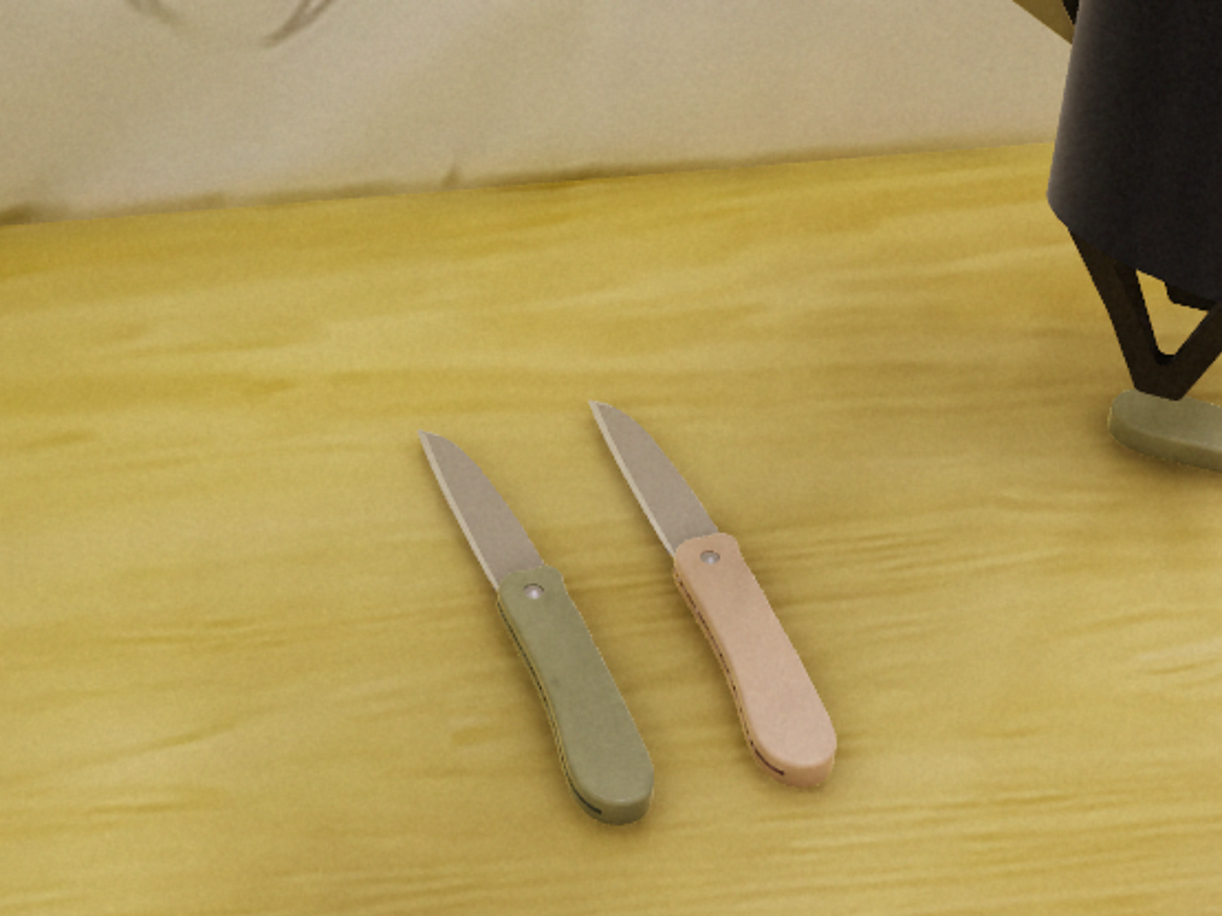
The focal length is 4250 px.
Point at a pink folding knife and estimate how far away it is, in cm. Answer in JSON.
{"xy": [800, 736], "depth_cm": 120.1}
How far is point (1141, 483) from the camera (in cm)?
131.1
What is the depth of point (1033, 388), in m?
1.34
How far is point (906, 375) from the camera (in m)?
1.34
